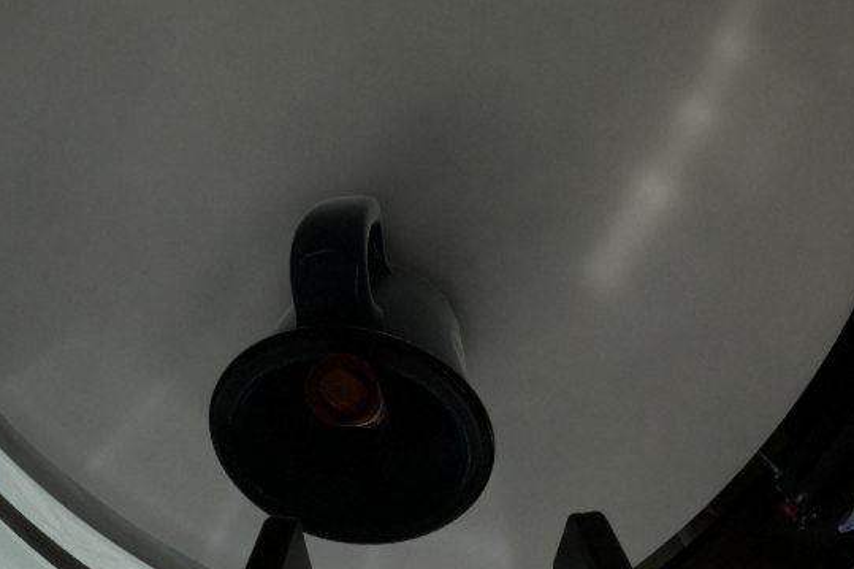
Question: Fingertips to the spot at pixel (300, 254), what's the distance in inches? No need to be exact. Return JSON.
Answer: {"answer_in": 4}

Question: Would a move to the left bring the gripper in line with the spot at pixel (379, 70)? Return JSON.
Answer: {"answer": true}

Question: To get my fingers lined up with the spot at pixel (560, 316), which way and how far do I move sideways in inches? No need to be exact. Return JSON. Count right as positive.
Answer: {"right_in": 3}

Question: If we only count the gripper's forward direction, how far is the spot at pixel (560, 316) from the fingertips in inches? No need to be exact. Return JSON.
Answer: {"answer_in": 6}

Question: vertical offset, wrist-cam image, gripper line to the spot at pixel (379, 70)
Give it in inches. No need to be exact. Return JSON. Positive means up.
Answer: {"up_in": 5}

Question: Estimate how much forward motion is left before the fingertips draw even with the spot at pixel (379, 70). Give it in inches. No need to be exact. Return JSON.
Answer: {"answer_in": 5}

